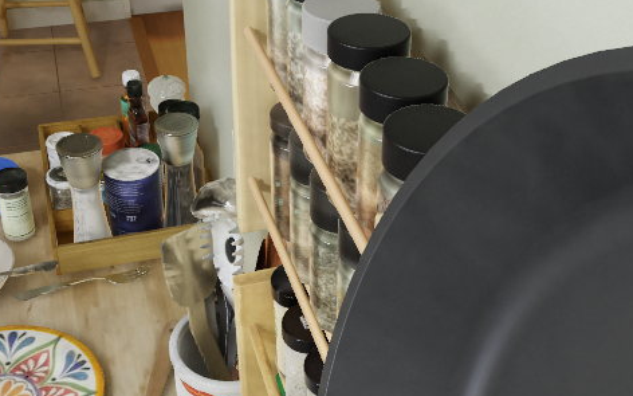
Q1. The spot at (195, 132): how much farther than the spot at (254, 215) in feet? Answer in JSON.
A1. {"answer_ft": 2.2}

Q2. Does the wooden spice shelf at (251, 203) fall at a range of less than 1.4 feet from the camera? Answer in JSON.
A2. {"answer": false}

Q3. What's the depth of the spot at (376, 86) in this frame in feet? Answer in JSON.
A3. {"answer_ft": 1.5}

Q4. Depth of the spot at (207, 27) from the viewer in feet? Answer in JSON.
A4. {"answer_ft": 4.7}

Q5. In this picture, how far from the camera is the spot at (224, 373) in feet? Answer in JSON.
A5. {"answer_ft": 3.7}

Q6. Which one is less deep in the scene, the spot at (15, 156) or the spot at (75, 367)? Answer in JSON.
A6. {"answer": "spot at (75, 367)"}

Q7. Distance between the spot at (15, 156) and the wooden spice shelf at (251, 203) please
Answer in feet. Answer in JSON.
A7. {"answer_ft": 3.5}

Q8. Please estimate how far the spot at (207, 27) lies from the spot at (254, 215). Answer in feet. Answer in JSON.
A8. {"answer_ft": 2.4}

